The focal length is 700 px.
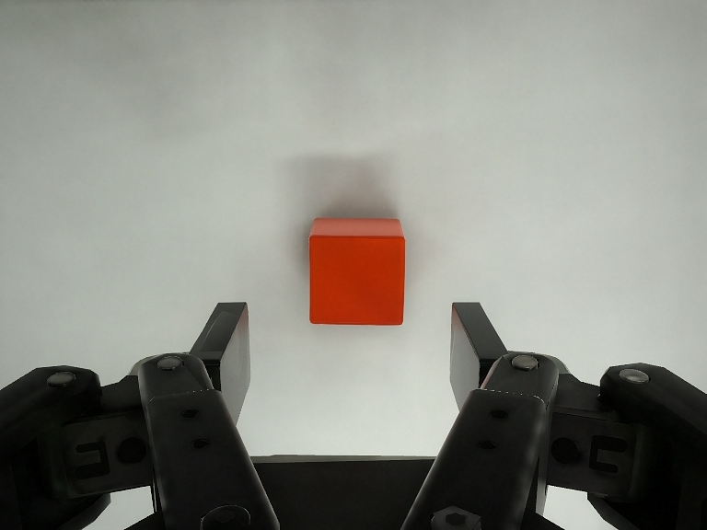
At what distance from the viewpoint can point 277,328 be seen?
0.832 feet

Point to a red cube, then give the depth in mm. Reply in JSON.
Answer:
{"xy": [367, 260], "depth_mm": 216}

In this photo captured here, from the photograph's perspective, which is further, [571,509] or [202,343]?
[571,509]

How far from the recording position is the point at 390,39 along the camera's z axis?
227 millimetres

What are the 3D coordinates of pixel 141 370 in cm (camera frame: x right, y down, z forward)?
(-3.9, 1.9, 12.8)

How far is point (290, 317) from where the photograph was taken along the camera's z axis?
0.829 ft

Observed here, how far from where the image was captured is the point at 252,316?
9.94 inches

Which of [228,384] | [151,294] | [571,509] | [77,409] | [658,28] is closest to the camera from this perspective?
[77,409]

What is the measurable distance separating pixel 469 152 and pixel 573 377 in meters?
0.117

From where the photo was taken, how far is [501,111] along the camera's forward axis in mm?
233

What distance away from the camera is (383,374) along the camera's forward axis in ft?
0.847

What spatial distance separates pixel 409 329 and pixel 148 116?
0.116 metres

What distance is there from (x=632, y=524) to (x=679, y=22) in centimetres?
17.1

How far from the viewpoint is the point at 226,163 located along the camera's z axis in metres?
0.238

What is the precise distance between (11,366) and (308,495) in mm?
202

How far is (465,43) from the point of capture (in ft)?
0.747

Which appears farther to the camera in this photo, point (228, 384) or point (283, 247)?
point (283, 247)

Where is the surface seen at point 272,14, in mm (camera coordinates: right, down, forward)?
(-26, -80, 225)
